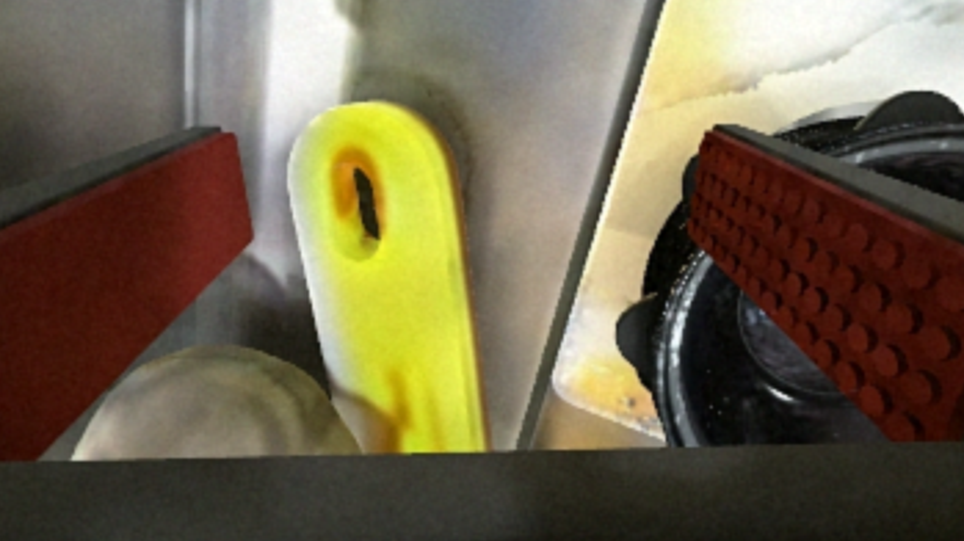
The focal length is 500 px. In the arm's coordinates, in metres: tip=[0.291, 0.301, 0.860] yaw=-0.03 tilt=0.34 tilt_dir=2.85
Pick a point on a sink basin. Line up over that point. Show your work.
Sink basin: pixel (567, 423)
Spot straight below the gripper: (622, 77)
Error right in the image ≈ 0.007 m, ignoring height (the point only appears left of the landing spot because of the viewpoint)
Error up in the image ≈ -0.186 m
Image right, in the arm's axes = (cos(yaw), sin(yaw)) = (cos(-0.03), sin(-0.03)) = (1.000, -0.030)
Image up, in the arm's axes = (-sin(yaw), cos(yaw)) = (0.030, 1.000)
Move = error right * image right + error up * image up = 0.007 * (1.000, -0.030) + (-0.186) * (0.030, 1.000) = (0.001, -0.186) m
Target = tip + move = (0.291, 0.301) + (0.001, -0.186) = (0.292, 0.115) m
Distance to move = sqrt(0.001^2 + (-0.186)^2) = 0.186 m
Lined up before the move (within 0.02 m)? 0.186 >= 0.02, so no
